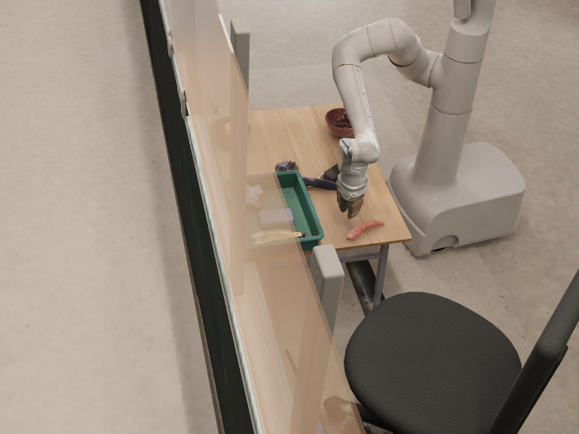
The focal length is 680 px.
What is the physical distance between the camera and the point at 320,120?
2743 mm

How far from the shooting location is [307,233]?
7.482 feet

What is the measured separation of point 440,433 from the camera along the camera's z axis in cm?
172.3

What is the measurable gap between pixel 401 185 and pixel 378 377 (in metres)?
1.179

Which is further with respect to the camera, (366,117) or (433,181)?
(433,181)

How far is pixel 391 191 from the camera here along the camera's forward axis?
2.920 meters

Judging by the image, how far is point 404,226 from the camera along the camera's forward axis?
2340 mm

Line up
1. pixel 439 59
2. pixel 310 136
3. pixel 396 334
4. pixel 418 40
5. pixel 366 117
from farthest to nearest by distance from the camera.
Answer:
pixel 310 136
pixel 439 59
pixel 418 40
pixel 366 117
pixel 396 334

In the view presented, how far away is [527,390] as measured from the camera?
1414mm

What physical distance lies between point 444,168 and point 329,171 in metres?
0.490

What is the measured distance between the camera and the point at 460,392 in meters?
1.811

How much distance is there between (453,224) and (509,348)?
0.895 metres

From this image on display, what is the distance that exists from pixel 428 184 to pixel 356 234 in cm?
58.0

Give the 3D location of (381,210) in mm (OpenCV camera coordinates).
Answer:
(325, -23, 2390)

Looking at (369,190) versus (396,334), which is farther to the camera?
(369,190)

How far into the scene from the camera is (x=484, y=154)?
9.605 feet

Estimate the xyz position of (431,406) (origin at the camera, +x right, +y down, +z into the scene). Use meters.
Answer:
(0.371, 0.495, 1.775)

